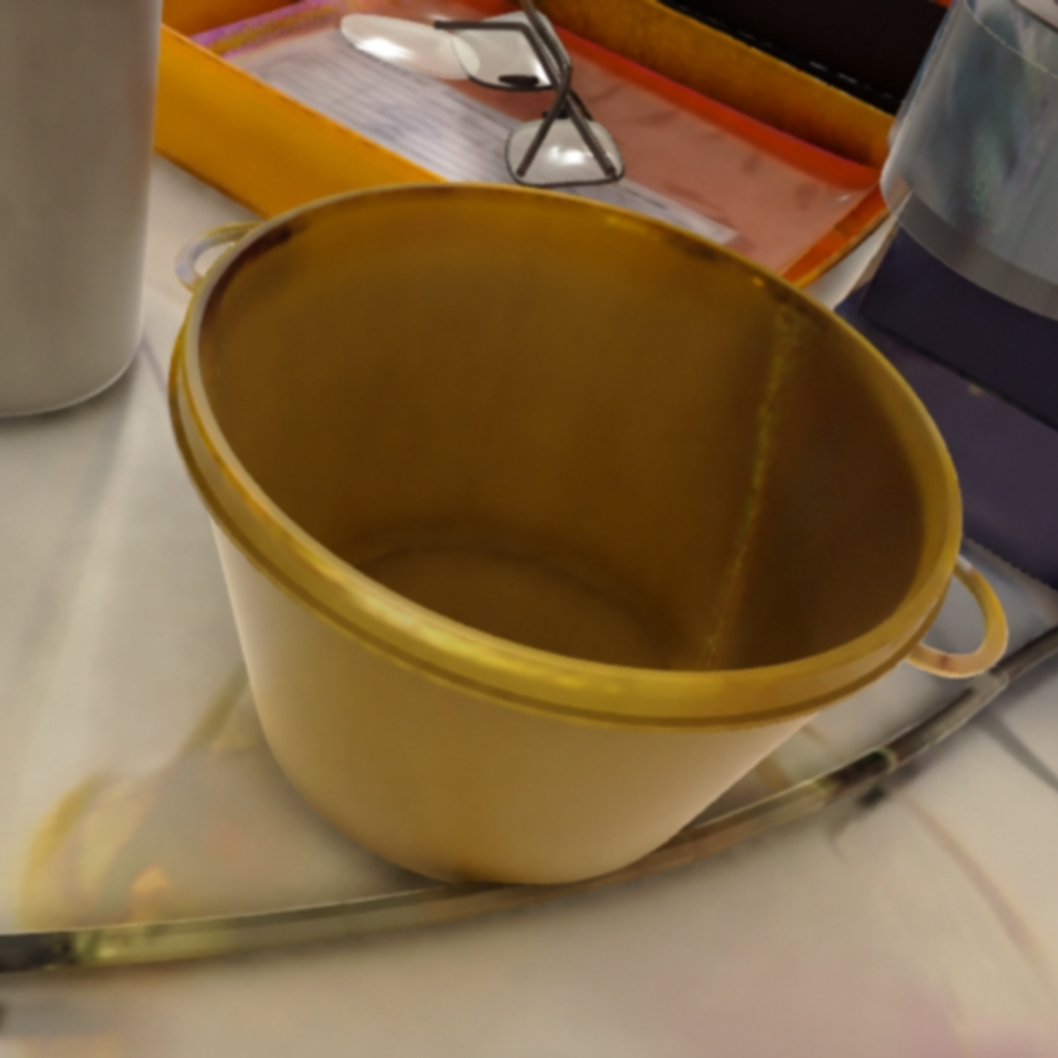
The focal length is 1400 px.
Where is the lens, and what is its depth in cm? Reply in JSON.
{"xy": [443, 54], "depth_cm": 49.7}
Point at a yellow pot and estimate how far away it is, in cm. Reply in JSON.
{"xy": [476, 574], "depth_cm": 32.4}
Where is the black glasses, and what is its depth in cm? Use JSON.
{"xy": [507, 43], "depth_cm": 50.4}
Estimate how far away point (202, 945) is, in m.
0.24
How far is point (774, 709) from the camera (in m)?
0.21
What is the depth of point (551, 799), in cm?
22.8
